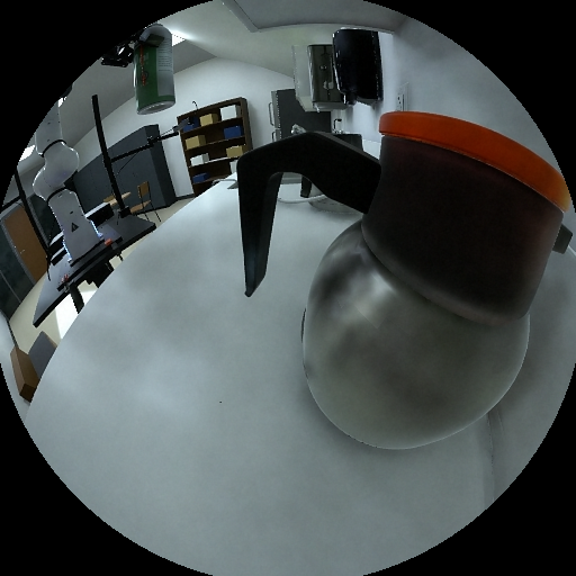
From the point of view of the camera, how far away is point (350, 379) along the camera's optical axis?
3.01 inches

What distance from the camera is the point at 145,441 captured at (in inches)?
4.62

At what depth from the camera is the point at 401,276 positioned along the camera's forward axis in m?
0.065

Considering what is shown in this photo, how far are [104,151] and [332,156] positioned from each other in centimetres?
117.9

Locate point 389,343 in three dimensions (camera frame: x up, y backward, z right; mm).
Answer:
(-19, -64, 36)

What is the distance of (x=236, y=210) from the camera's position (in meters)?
0.475

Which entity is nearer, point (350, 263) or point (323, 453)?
point (350, 263)

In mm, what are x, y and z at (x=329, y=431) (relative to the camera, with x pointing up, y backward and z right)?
(-111, -130, 32)

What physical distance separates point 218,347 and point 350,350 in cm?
15.9

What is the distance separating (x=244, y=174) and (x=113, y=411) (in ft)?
0.838

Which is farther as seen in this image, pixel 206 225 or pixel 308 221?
pixel 206 225

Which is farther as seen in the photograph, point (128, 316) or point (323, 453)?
point (128, 316)

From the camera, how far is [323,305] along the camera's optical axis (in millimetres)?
94

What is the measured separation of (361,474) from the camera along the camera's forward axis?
100 mm

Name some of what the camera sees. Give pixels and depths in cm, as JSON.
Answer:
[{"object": "steel coffee pot", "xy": [399, 320], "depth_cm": 6.3}, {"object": "spray can", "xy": [165, 98], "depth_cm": 17.0}]

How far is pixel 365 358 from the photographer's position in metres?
0.070

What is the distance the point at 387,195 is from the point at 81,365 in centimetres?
37.6

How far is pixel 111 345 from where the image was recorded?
0.197 metres
